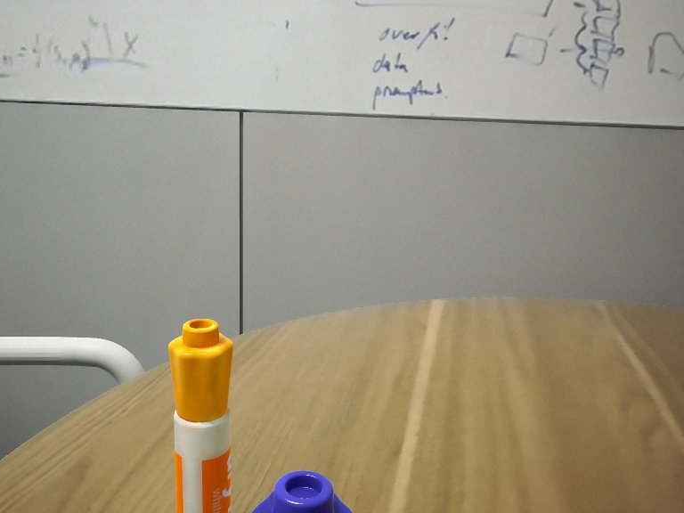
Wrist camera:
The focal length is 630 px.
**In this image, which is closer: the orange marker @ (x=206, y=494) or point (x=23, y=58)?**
The orange marker @ (x=206, y=494)

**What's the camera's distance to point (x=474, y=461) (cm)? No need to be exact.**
~39 cm

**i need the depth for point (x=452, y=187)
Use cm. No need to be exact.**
~104 cm

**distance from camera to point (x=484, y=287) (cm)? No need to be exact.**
~106 cm

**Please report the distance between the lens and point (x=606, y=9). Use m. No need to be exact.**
~0.91 m

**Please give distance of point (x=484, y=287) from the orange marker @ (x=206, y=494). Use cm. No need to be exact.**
~91 cm

